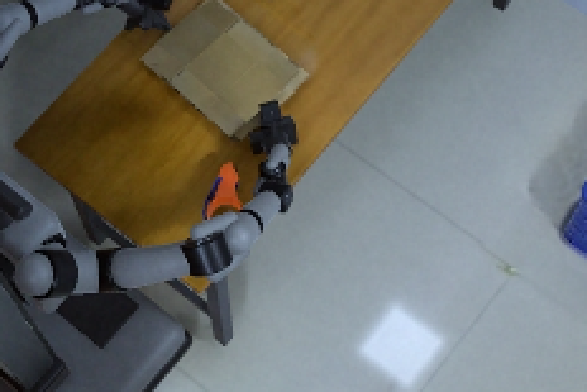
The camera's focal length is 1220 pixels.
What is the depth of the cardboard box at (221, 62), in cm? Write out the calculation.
Real size ≈ 23.0 cm
Opposite edges: (188, 100), (252, 29)
Apparent size = √((252 - 188)² + (100 - 29)²) = 96 px
Depth = focal length · real size / apparent size = 1220 · 23.0 / 96 = 292.3 cm
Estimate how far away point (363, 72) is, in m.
2.773
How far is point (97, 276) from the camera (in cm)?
240.2
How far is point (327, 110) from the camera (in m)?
2.742
